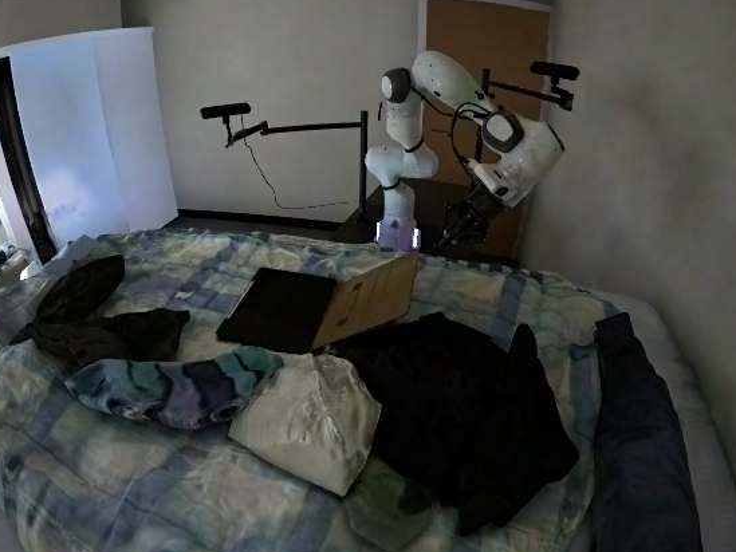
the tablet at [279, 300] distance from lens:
89.5 centimetres
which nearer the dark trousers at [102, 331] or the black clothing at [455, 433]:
The black clothing
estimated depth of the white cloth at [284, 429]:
50.7 centimetres
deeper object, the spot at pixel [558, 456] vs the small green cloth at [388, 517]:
The spot at pixel [558, 456]
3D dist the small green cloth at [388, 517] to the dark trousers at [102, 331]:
66.2 centimetres
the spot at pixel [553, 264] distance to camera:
209.0 centimetres
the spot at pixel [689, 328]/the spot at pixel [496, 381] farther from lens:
The spot at pixel [689, 328]
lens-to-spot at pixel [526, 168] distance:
65.3 centimetres
